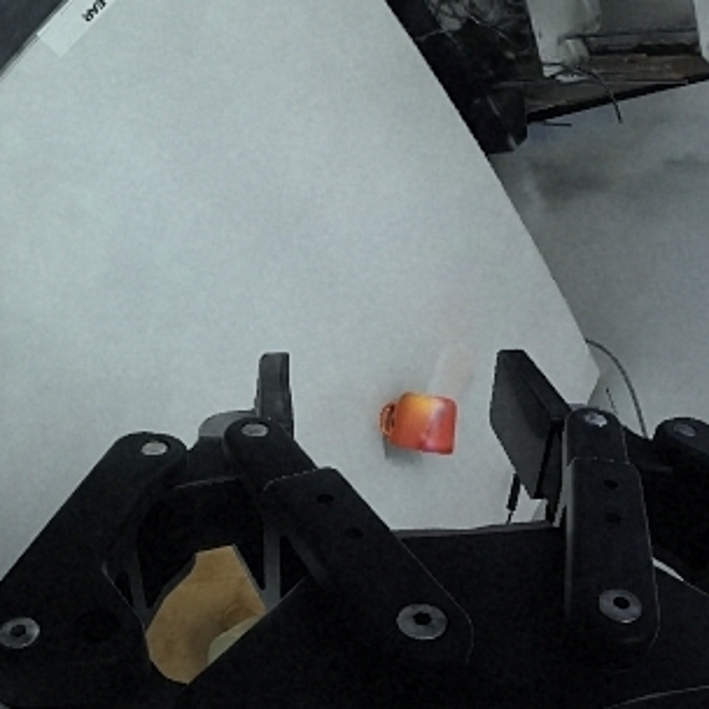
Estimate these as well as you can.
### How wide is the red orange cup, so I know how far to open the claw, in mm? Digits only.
46

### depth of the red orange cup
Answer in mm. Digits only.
551

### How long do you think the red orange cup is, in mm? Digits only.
65

